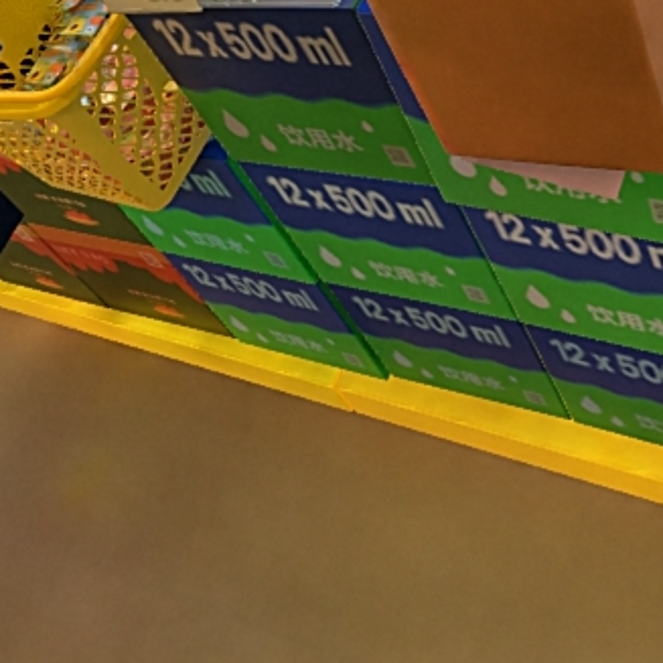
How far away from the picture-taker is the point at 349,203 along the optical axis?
1332 mm

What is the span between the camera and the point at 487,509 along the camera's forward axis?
1714mm

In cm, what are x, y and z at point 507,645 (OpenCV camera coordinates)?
(23.2, 40.9, 160.7)

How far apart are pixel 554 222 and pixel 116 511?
1.087m

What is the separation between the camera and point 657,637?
60.56 inches

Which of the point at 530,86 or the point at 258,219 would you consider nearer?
the point at 530,86

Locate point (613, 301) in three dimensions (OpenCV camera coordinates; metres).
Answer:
(0.301, -0.034, 1.261)

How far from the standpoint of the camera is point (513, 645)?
5.263 ft

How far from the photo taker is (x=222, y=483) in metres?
1.915

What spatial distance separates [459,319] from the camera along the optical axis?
4.889ft

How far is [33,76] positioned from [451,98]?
77.5cm

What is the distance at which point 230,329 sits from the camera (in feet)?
6.202

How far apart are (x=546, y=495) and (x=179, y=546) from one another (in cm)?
58.5

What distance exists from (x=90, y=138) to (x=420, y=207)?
36.1 cm

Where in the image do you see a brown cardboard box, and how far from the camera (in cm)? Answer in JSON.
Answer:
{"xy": [546, 3], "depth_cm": 67.6}

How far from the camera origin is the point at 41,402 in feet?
7.086
